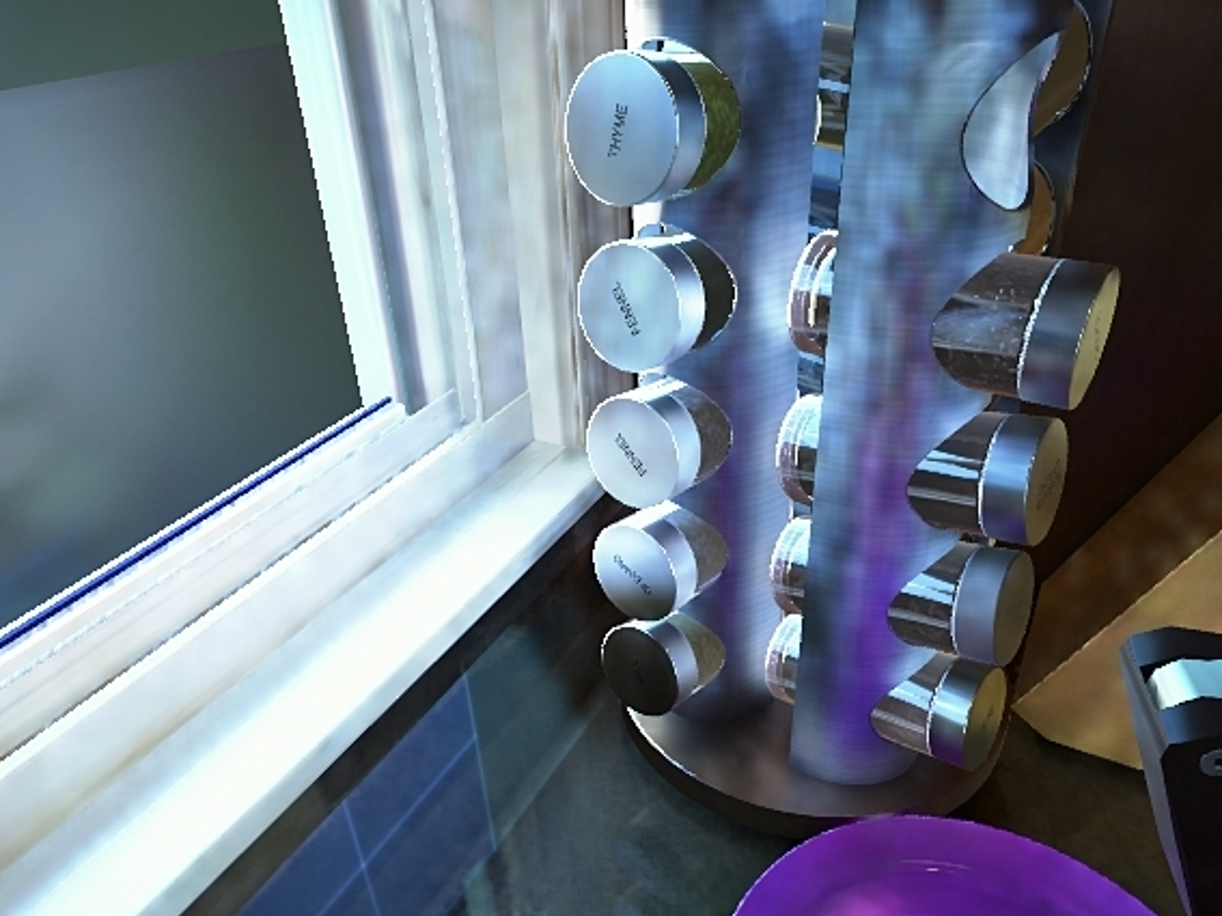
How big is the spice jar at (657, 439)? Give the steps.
Real size ≈ 5.3 cm
Opposite edges: (595, 471), (719, 409)
Size in the image = sqrt((719 - 595)^2 + (471 - 409)^2) = 139 px
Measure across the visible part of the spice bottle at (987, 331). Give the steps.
Real size ≈ 4.2 cm
Opposite edges: (971, 387), (1010, 252)
Size in the image = sqrt((1010 - 971)^2 + (387 - 252)^2) = 141 px
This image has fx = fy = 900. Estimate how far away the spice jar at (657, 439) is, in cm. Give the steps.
Distance = focal length * real size / size in the image = 900 * 5.3 / 139 = 34.3 cm
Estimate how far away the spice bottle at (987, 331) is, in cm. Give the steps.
Distance = focal length * real size / size in the image = 900 * 4.2 / 141 = 26.8 cm
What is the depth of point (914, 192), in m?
0.26
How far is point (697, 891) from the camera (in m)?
0.39
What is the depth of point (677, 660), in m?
0.38
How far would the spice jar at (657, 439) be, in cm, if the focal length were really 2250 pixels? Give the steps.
Distance = focal length * real size / size in the image = 2250 * 5.3 / 139 = 85.8 cm
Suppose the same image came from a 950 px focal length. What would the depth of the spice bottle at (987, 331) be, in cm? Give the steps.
Distance = focal length * real size / size in the image = 950 * 4.2 / 141 = 28.3 cm
